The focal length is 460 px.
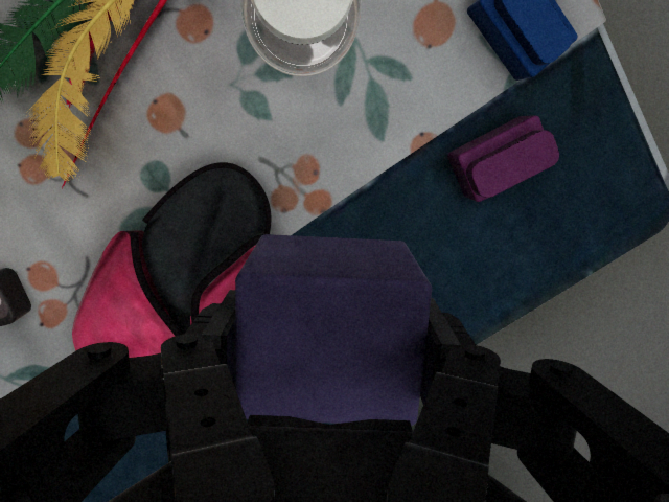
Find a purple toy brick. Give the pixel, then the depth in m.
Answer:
[501, 151], 0.300 m

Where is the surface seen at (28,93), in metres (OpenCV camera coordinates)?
(-0.200, -0.103, 0.301)

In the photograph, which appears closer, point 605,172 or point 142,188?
point 142,188

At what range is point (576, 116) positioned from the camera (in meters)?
0.333

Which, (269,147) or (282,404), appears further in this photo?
(269,147)

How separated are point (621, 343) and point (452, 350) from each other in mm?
1341

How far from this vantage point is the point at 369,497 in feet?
0.226

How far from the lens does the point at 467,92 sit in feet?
1.058

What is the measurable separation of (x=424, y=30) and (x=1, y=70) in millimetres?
261

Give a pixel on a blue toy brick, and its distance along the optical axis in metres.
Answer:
(541, 43), 0.284 metres

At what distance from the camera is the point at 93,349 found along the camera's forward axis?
0.340 ft

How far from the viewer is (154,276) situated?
30.7 centimetres

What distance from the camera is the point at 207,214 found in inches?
12.03

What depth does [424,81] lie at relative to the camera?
318 millimetres

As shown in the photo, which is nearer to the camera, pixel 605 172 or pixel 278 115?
pixel 278 115

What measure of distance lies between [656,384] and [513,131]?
1297 millimetres

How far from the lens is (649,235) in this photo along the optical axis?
0.362m

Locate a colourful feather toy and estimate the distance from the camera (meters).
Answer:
(94,31), 0.252 meters

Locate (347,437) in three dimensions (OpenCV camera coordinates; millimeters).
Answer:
(2, 33, 82)

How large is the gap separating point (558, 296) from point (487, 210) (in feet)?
3.114
